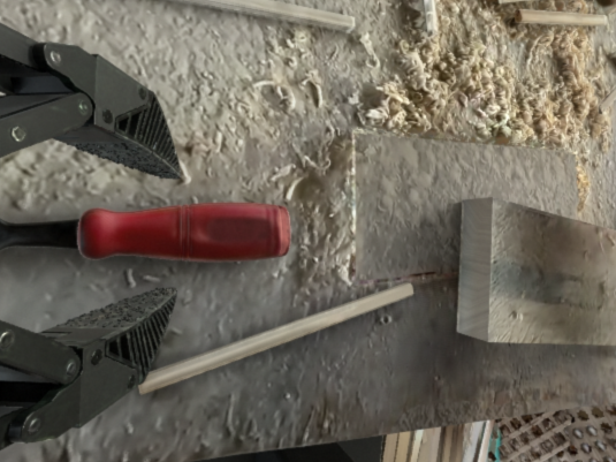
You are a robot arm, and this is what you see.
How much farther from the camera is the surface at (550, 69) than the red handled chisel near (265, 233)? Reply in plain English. Approximately 16.6cm.
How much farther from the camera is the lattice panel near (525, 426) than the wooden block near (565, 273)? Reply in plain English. Approximately 88.8cm.
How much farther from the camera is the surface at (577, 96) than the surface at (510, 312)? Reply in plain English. Approximately 9.5cm.
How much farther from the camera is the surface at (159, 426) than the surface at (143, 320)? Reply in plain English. Approximately 7.3cm.
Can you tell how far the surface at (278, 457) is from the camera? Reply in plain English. About 73.5cm from the camera.
